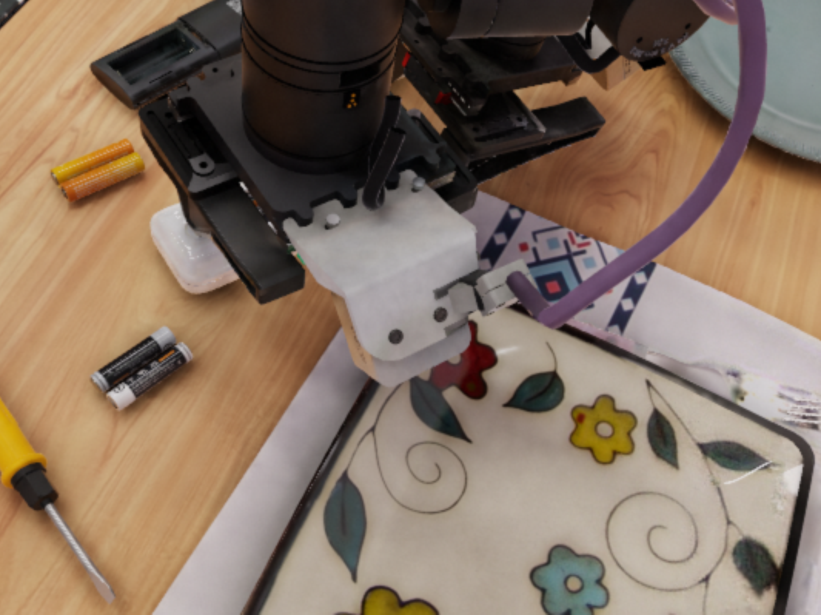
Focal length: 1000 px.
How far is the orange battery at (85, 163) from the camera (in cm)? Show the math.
Physical size ≈ 4.4 cm
Opposite edges: (52, 179), (130, 143)
Size in the image = √((130 - 52)² + (179 - 143)²) = 86 px
Depth = focal length · physical size / size in the image = 1000 · 4.4 / 86 = 51.2 cm
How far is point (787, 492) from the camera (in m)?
0.484
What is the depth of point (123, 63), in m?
0.567
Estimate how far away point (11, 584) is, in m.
0.417
